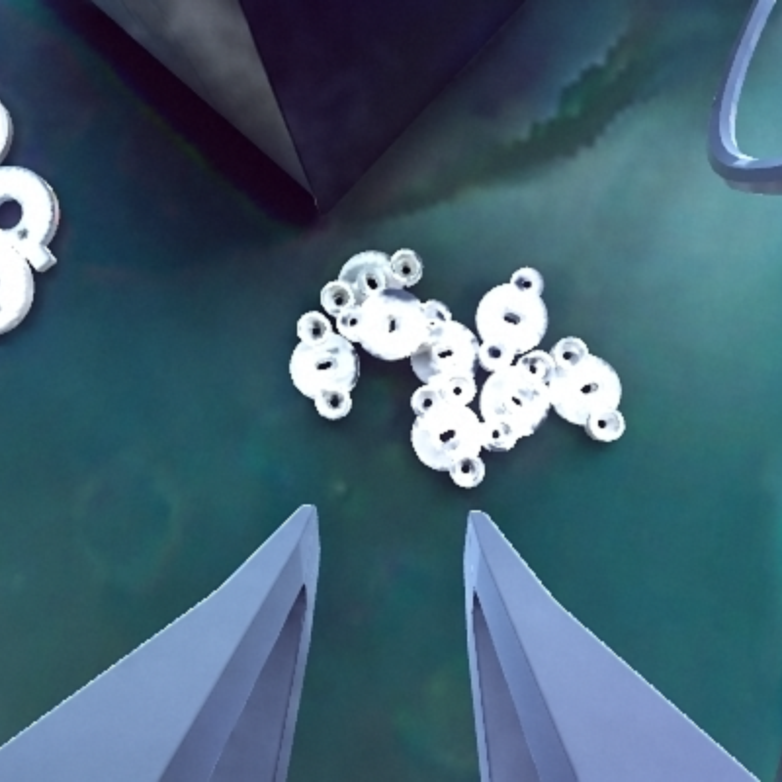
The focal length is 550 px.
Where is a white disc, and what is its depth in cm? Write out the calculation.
Pixel: (315, 384)
Edges: (299, 389), (349, 342)
Size in the image = √((349 − 299)² + (389 − 342)²) = 69 px
Actual size ≈ 1.8 cm
Depth = focal length × actual size ÷ size in the image = 550 × 1.8 ÷ 69 = 14.3 cm
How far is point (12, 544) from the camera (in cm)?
14.7
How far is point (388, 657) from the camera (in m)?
0.14
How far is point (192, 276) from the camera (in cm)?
15.2
